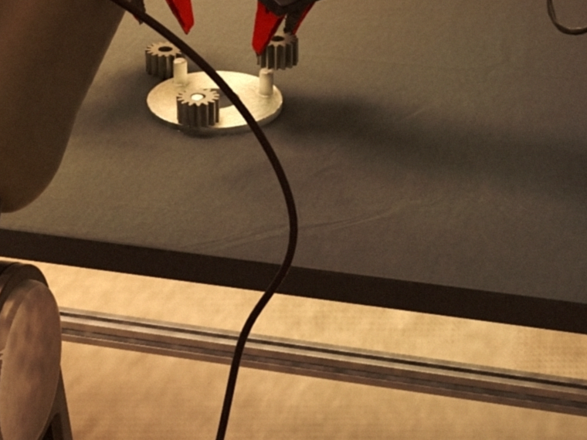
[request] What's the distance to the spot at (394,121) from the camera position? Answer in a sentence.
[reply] Measured from the camera, the spot at (394,121) is 1.46 meters away.
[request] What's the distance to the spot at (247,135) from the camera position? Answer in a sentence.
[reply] Measured from the camera, the spot at (247,135) is 1.43 meters away.
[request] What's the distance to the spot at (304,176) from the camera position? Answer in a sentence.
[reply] Measured from the camera, the spot at (304,176) is 1.35 meters away.
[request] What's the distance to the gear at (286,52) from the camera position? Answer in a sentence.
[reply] Measured from the camera, the gear at (286,52) is 1.45 meters away.
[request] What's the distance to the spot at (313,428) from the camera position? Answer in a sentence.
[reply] Measured from the camera, the spot at (313,428) is 2.48 meters away.
